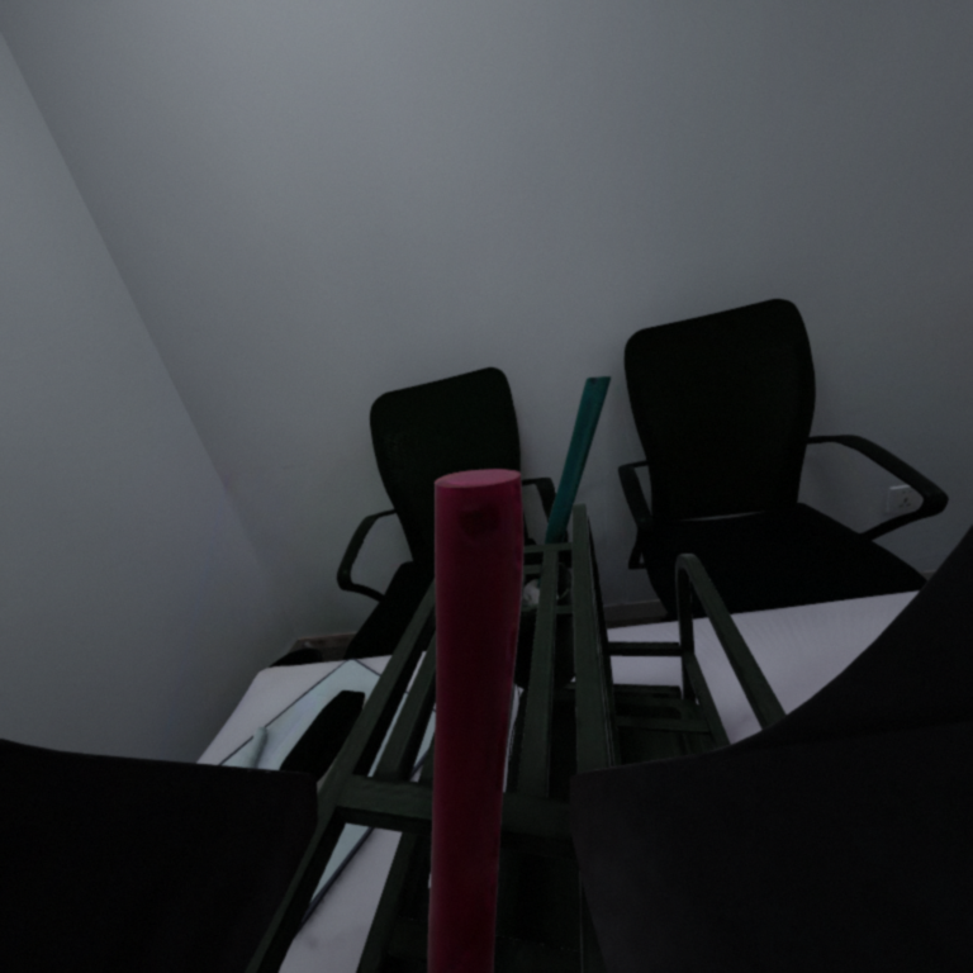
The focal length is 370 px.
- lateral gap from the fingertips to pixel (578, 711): right by 4cm
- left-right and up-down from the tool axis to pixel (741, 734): right by 25cm and down by 18cm
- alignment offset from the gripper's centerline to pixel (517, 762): right by 4cm and down by 20cm
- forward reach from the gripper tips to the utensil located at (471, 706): 1cm
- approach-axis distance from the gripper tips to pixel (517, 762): 26cm
